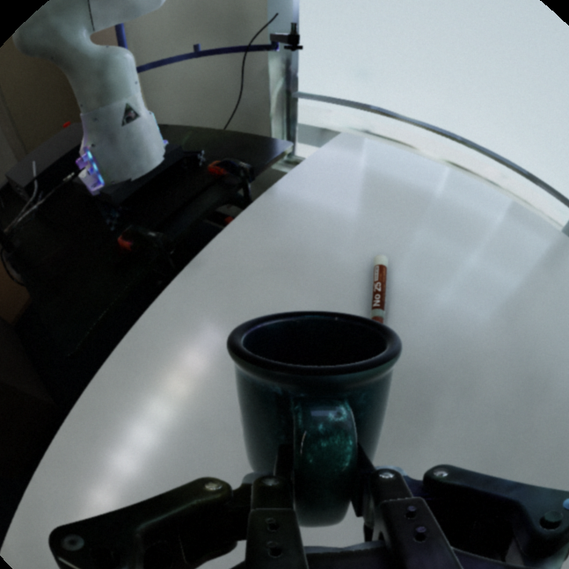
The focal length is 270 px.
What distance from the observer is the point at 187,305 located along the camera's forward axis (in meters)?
0.33

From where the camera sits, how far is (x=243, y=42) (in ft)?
2.21

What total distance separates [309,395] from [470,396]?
257mm

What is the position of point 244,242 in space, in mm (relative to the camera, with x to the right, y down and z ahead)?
(-60, -63, 391)

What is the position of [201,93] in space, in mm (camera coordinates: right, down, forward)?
(-363, -831, 925)

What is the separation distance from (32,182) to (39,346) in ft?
4.40

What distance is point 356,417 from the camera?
0.385 ft

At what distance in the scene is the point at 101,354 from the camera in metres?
1.15

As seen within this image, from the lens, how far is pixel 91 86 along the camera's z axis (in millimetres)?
250

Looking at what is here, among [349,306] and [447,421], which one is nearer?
[447,421]

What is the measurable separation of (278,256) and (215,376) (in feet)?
0.60

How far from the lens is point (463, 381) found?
25.4 centimetres

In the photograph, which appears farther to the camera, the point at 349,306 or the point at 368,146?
the point at 368,146

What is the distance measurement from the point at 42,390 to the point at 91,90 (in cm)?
144.7

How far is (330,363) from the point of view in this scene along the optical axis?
0.20 meters

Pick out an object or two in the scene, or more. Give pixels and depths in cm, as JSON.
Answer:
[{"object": "dark teal cup", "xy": [291, 371], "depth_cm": 11.0}, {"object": "marker", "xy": [377, 276], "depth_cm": 32.6}]

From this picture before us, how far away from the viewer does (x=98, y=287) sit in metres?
0.33
